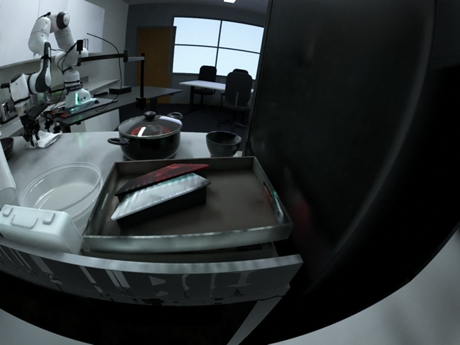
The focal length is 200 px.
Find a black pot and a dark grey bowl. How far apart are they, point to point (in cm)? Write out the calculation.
Black pot: pixel (170, 145), depth ≈ 68.4 cm
Dark grey bowl: pixel (224, 141), depth ≈ 78.6 cm
Offset across the image ≈ 19.0 cm
Depth offset = 78.6 − 68.4 = 10.2 cm
Straight-line distance = √(offset across the image² + depth offset²) = √(19.0² + 10.2²) = 21.6 cm
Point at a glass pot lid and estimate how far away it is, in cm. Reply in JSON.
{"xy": [164, 125], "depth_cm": 67.6}
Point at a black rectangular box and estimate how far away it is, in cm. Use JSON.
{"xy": [184, 199], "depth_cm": 41.8}
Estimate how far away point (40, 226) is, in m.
0.228
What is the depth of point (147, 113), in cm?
67.2
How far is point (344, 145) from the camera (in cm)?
32.6
